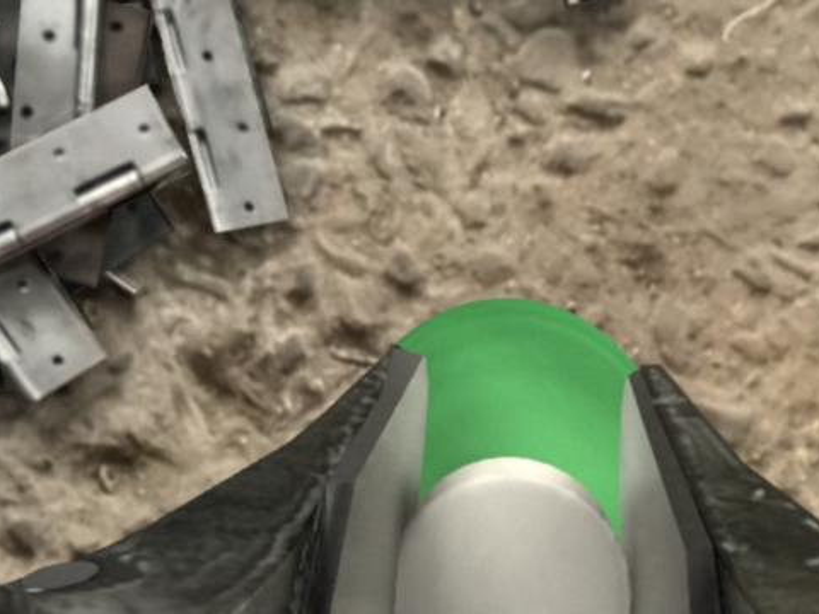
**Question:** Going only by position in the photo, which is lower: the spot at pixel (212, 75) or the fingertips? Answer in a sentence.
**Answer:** The fingertips are lower in the photo.

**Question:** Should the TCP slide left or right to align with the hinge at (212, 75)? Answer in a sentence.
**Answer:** Relative to the gripper, the hinge at (212, 75) is on the left.

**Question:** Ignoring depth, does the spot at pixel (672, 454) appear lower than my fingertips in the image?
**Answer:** Yes.

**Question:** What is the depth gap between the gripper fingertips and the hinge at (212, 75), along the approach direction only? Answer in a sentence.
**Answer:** In the pointing direction, the distance still to close between the jaws and the hinge at (212, 75) is 27.2 cm.

